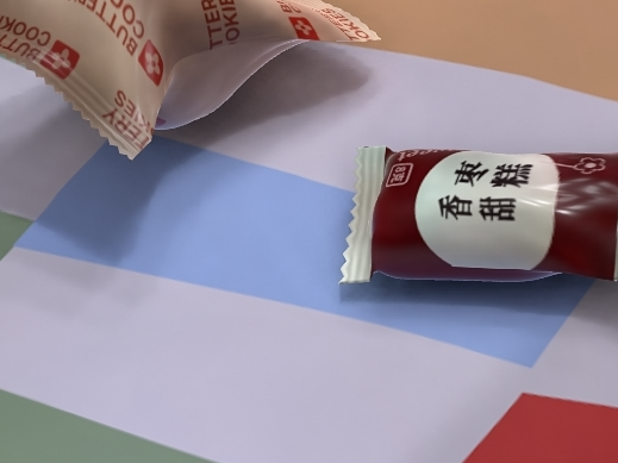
Prompt: how far the tan cookie packet at x=170, y=64 from the dark red candy packet at x=528, y=214
Answer in m.
Response: 0.080 m

Prompt: Checking: how far is the surface at x=394, y=192 from my camera right now in m?
Response: 0.724 m

Prompt: i need the depth for the dark red candy packet at x=528, y=214
Answer in m.
Response: 0.712 m

Prompt: camera to the tan cookie packet at x=170, y=64 distance pls
Answer in m.
Response: 0.749 m

Prompt: What's the distance from my viewpoint to the surface at x=450, y=176 in m?
Response: 0.721 m

